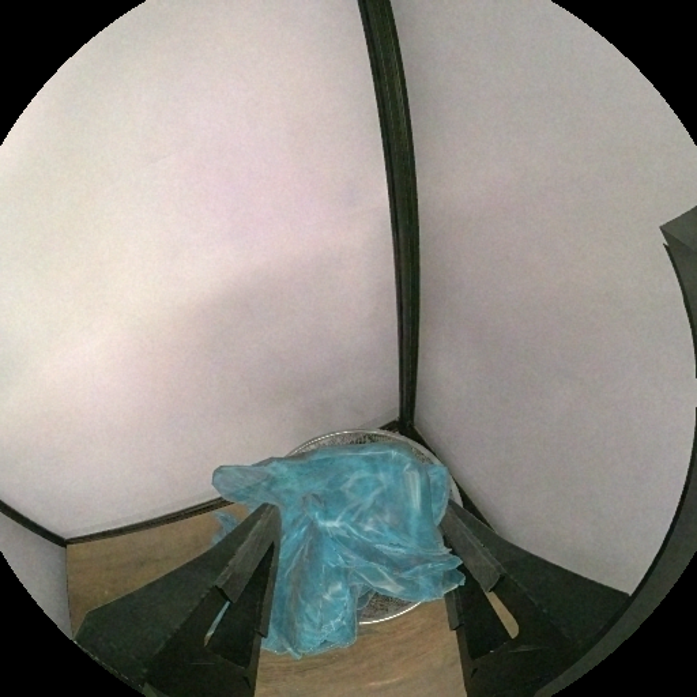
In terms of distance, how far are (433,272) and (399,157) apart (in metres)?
0.17

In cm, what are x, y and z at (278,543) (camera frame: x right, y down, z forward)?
(-2.5, 7.1, 8.1)

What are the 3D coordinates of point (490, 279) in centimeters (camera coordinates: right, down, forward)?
(16.0, -7.8, 27.8)

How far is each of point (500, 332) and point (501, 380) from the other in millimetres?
68

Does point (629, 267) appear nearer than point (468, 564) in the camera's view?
No

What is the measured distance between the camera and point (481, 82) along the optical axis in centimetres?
14.9

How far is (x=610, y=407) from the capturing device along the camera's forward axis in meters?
0.17

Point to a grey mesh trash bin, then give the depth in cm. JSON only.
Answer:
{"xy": [305, 444], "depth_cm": 33.5}

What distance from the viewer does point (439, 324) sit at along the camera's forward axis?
417mm

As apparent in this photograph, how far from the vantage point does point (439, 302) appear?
15.51 inches

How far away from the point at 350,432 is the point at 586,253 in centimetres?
32.1

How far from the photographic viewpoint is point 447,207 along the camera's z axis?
29.0 cm

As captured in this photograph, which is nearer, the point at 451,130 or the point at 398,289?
the point at 451,130

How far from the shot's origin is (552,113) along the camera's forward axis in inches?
4.59

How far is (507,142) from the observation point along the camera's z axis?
17.1cm

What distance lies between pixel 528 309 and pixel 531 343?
3.9cm

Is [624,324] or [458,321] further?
[458,321]

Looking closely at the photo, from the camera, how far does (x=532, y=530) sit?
324 mm

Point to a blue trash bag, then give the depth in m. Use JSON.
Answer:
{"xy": [326, 587], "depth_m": 0.066}
